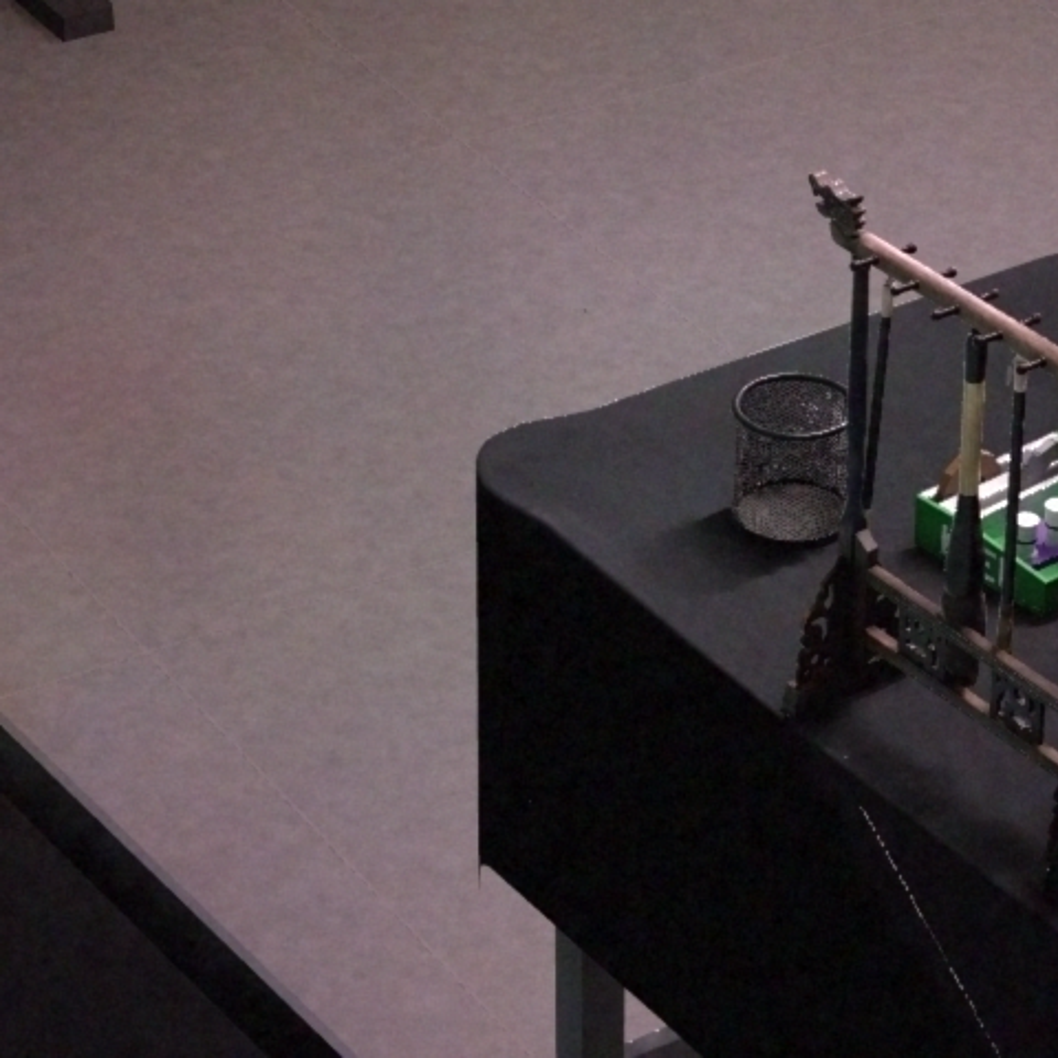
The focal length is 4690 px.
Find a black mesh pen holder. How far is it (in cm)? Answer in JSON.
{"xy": [765, 514], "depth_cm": 333.2}
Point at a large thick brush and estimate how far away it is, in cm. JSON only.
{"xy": [962, 554], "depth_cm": 299.8}
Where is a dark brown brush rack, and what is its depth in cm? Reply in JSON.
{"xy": [858, 668], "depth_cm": 313.7}
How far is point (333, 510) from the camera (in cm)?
477.0
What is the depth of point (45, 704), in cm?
446.1
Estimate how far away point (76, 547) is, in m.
4.702
